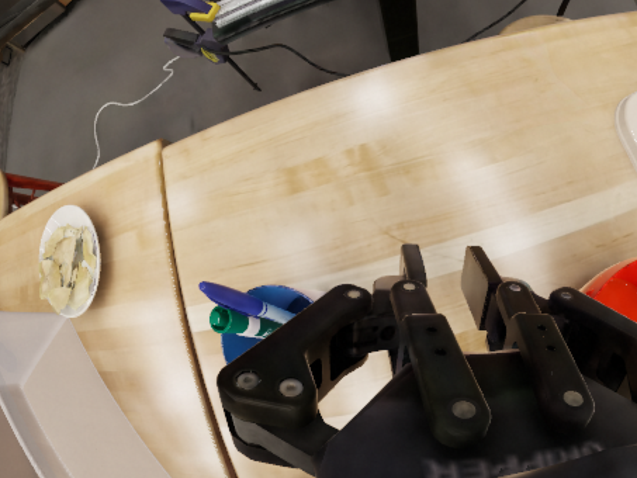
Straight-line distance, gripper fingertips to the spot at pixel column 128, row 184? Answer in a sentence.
From the fingertips, the distance to the spot at pixel column 128, row 184 comes to 378 millimetres.
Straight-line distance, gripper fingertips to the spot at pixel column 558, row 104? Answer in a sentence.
From the fingertips, the distance to the spot at pixel column 558, row 104 comes to 242 millimetres.
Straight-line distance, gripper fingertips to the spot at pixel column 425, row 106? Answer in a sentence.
From the fingertips, the distance to the spot at pixel column 425, row 106 comes to 204 millimetres.
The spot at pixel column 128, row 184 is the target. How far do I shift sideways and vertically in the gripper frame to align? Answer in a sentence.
To center the spot at pixel column 128, row 184 on the tool axis, the gripper moves 316 millimetres to the left and 17 millimetres down.
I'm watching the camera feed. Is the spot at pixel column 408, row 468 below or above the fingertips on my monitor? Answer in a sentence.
In the picture, the spot at pixel column 408, row 468 is below the fingertips.
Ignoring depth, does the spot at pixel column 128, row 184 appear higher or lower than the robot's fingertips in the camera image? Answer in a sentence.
The spot at pixel column 128, row 184 is higher in the camera image.
